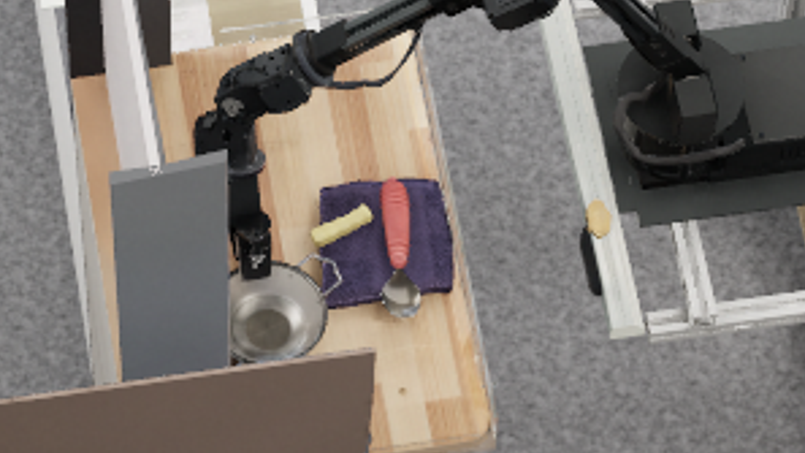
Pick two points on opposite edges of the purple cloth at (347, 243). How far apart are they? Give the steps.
Actual size ~ 5.6 cm
Opposite edges: (320, 247), (387, 239)
Apparent size = sqrt((387 - 320)**2 + (247 - 239)**2) = 67 px
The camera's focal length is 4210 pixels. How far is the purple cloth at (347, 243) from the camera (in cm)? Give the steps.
Distance from the camera = focal length * actual size / apparent size = 4210 * 5.6 / 67 = 351.9 cm
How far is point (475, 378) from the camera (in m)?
3.42
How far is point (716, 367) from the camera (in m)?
4.09
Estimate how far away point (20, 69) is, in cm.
424.4
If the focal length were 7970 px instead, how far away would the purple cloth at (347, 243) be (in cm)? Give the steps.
Distance from the camera = focal length * actual size / apparent size = 7970 * 5.6 / 67 = 666.1 cm
